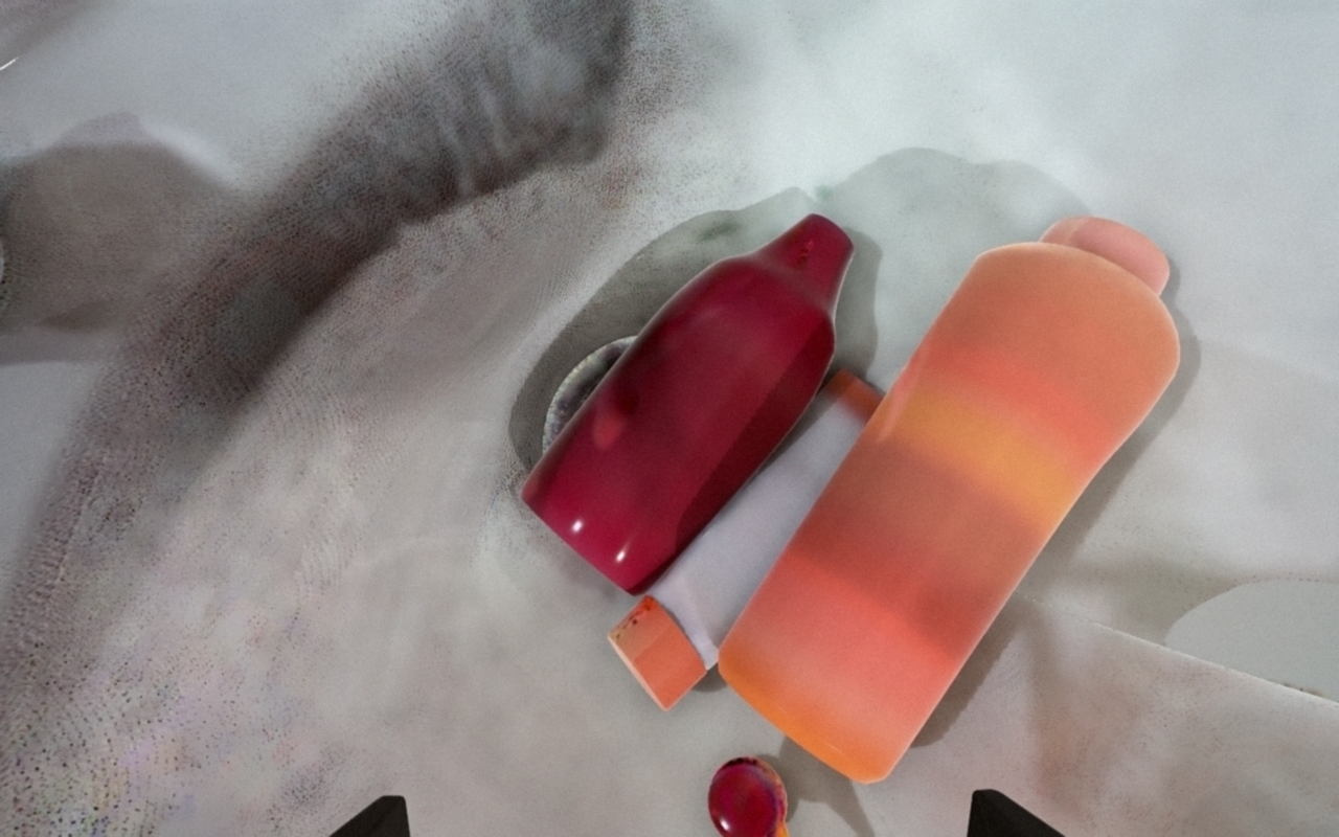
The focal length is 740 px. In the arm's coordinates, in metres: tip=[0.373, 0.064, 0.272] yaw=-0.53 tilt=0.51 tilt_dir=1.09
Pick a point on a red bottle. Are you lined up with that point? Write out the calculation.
Red bottle: pixel (695, 392)
Spot straight below the gripper: (691, 667)
Error right in the picture ≈ 0.003 m
Error up in the picture ≈ 0.106 m
Picture right, in the arm's axes = (cos(yaw), sin(yaw)) = (cos(-0.53), sin(-0.53)) = (0.863, -0.506)
Picture up, in the arm's axes = (-sin(yaw), cos(yaw)) = (0.506, 0.863)
Move = error right * picture right + error up * picture up = 0.003 * (0.863, -0.506) + 0.106 * (0.506, 0.863) = (0.056, 0.090) m
Target = tip + move = (0.373, 0.064) + (0.056, 0.090) = (0.429, 0.154) m
Length of the move = sqrt(0.056^2 + 0.090^2) = 0.106 m
Lined up (within 0.02 m)? 0.106 >= 0.02, so no
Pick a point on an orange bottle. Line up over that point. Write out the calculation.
Orange bottle: pixel (1093, 313)
Spot straight below the gripper: (691, 667)
Error right in the picture ≈ 0.131 m
Error up in the picture ≈ 0.116 m
Picture right, in the arm's axes = (cos(yaw), sin(yaw)) = (cos(-0.53), sin(-0.53)) = (0.863, -0.506)
Picture up, in the arm's axes = (-sin(yaw), cos(yaw)) = (0.506, 0.863)
Move = error right * picture right + error up * picture up = 0.131 * (0.863, -0.506) + 0.116 * (0.506, 0.863) = (0.172, 0.034) m
Target = tip + move = (0.373, 0.064) + (0.172, 0.034) = (0.545, 0.098) m
Length of the move = sqrt(0.172^2 + 0.034^2) = 0.175 m
Lined up already (within 0.02 m)? 0.175 >= 0.02, so no
